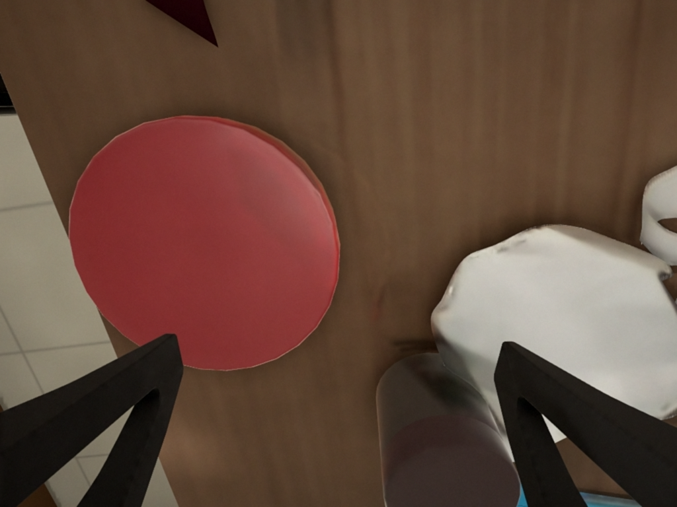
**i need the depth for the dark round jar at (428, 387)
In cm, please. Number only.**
18.1

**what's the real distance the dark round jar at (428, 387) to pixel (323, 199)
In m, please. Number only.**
0.097

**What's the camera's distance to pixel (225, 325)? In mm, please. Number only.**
174

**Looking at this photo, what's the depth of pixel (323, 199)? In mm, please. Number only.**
154

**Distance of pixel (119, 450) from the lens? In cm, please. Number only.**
9.4

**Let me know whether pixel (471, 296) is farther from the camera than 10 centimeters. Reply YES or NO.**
YES.

